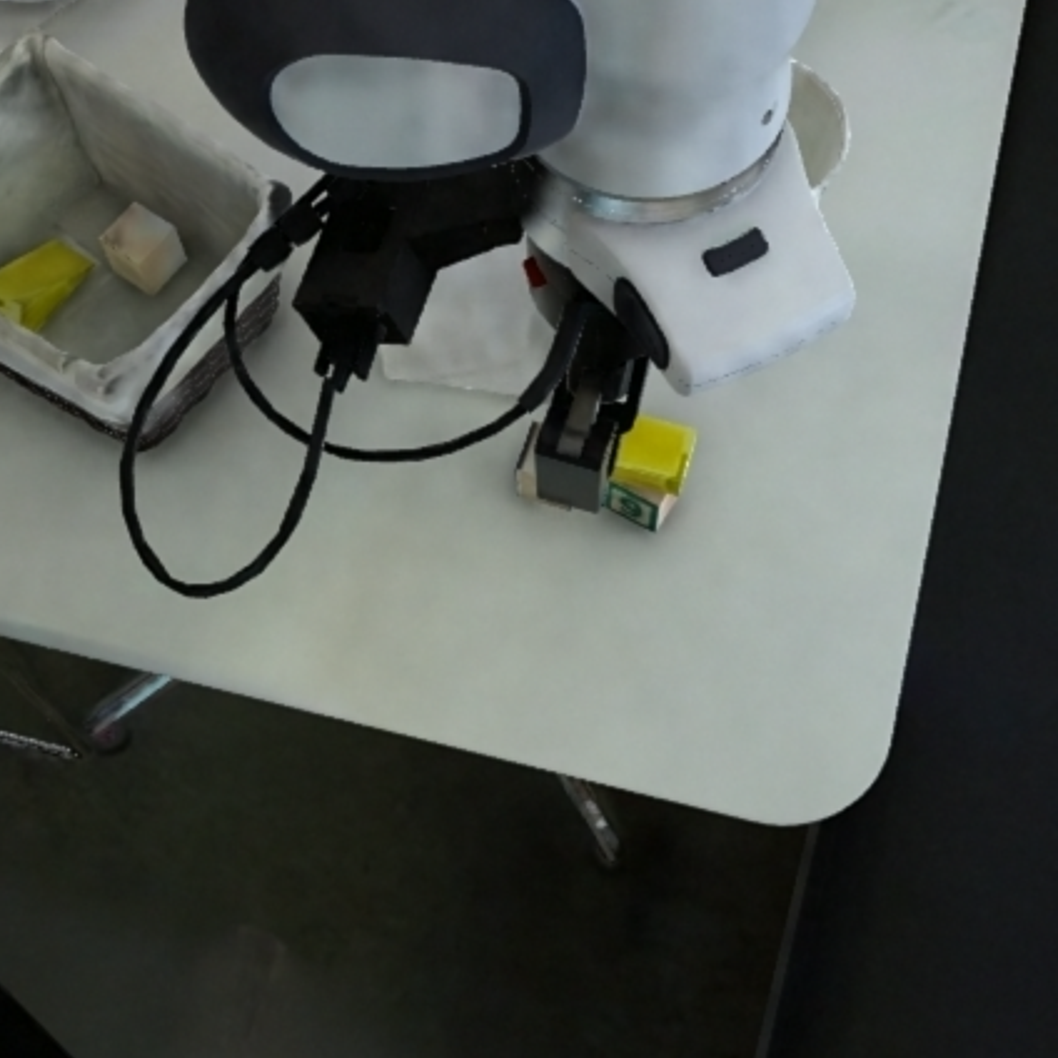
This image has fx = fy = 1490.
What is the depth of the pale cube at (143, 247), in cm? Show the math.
True span ≈ 3.8 cm
Endpoints: (117, 222), (172, 276)
Span in pixels = √((172 - 117)² + (276 - 222)²) = 77 px
Distance from the camera = focal length · true span / span in pixels = 1490 · 3.8 / 77 = 73.5 cm
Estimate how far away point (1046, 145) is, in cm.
109.3
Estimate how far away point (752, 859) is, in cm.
139.3
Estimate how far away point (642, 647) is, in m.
0.70
